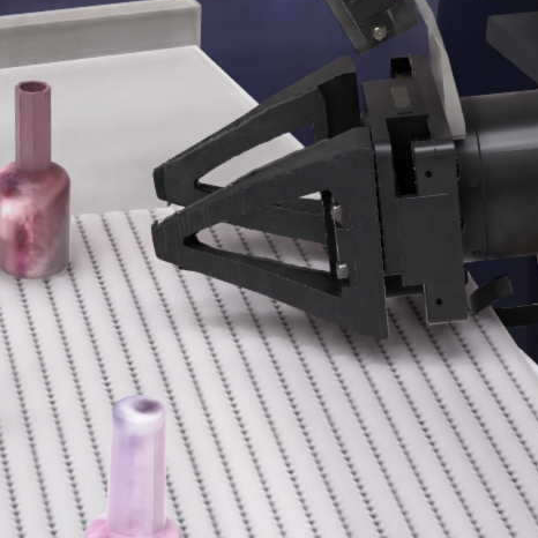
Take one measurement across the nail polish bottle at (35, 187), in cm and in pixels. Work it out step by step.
Actual span ≈ 7.0 cm
Edges: (35, 81), (35, 279)
Span in pixels = 279 - 81 = 198 px
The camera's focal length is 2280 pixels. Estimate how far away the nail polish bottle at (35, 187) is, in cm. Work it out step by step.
Depth = focal length × actual span / span in pixels = 2280 × 7.0 / 198 = 80.6 cm
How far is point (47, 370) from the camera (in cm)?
74.9
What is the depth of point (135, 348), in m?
0.77
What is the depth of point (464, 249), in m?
0.78
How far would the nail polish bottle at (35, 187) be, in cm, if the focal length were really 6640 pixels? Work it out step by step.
Depth = focal length × actual span / span in pixels = 6640 × 7.0 / 198 = 234.7 cm
